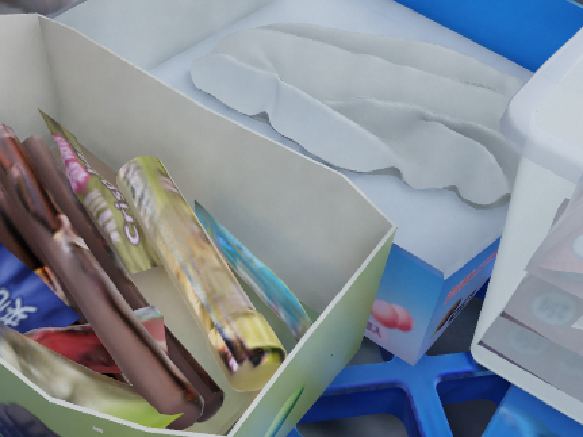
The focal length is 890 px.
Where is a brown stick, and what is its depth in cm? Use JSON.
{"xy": [150, 386], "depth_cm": 30.1}
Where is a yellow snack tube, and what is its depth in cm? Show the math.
Pixel: (257, 345)
Opposite edges: (175, 286), (223, 258)
Apparent span = sqrt((223 - 175)**2 + (286 - 258)**2) = 56 px
Actual span ~ 2.3 cm
Distance from the camera = focal length * actual span / apparent span = 890 * 2.3 / 56 = 36.6 cm
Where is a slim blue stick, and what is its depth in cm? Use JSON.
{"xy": [298, 328], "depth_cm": 38.5}
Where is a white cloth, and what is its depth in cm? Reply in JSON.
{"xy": [369, 84], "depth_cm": 53.3}
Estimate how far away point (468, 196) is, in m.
0.50
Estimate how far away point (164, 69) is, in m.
0.55
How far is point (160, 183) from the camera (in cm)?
40.9
